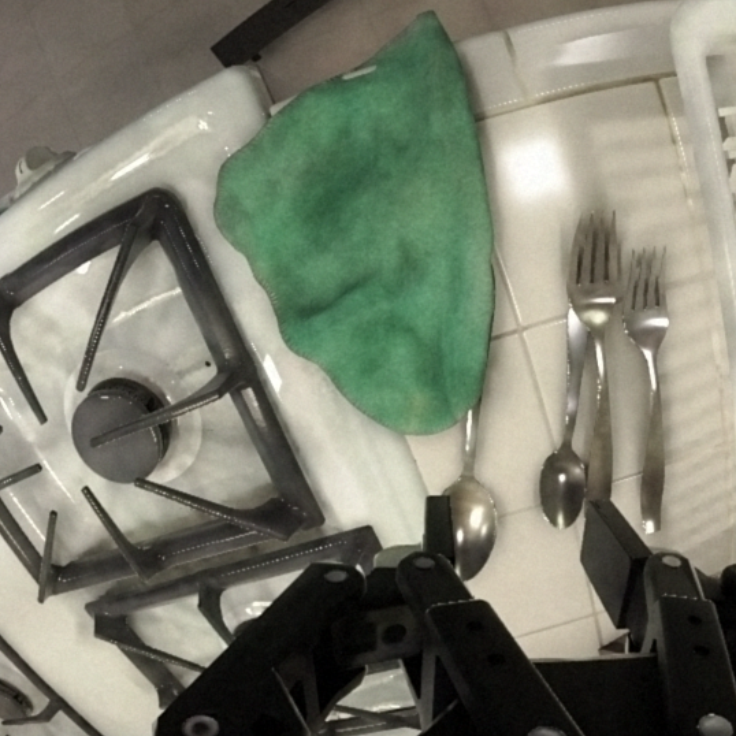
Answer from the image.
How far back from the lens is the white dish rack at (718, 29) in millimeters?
138
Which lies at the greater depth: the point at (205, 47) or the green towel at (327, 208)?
point at (205, 47)
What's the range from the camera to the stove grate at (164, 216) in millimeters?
283
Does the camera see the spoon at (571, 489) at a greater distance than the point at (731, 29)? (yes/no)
Yes
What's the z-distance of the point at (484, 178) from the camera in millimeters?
259
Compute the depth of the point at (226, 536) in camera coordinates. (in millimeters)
358
